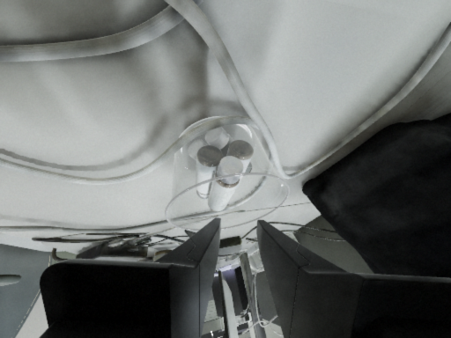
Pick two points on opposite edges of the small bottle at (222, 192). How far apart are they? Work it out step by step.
Physical size ≈ 2.2 cm
Edges: (211, 186), (230, 197)
Size in the image = √((230 - 211)² + (197 - 186)²) = 22 px
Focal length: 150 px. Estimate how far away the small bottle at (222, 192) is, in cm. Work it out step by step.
Depth = focal length × physical size / size in the image = 150 × 2.2 / 22 = 15.0 cm
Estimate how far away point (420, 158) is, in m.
0.18
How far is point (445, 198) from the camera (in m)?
0.16
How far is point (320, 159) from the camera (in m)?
0.24
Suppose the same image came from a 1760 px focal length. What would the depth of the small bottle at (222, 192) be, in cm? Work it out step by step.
Depth = focal length × physical size / size in the image = 1760 × 2.2 / 22 = 176.0 cm
